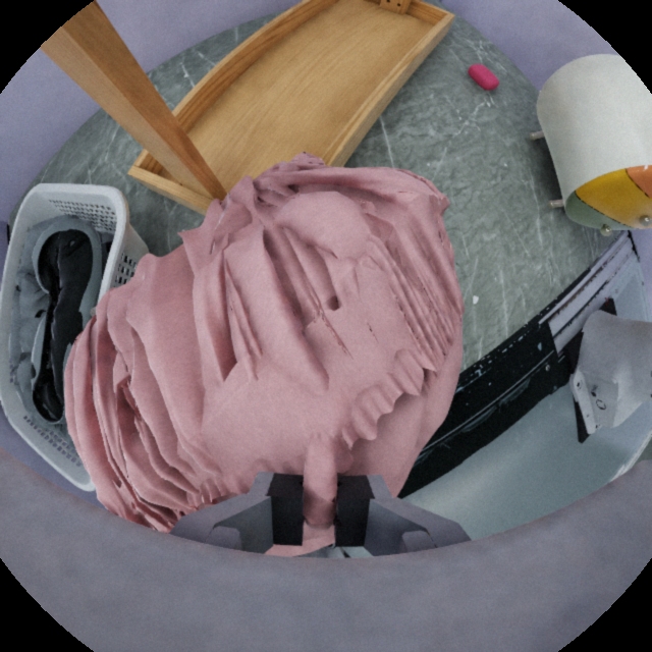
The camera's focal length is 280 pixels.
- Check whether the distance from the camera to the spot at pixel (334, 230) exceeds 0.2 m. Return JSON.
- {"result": false}
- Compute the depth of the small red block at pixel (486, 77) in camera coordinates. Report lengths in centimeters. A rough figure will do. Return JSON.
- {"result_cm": 26}
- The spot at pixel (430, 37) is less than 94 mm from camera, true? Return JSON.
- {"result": false}
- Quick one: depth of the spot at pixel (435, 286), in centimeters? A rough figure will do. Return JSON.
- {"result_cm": 10}
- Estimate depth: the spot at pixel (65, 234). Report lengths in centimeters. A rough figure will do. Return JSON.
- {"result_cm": 20}
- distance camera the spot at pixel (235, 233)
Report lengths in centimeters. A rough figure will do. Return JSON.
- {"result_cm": 17}
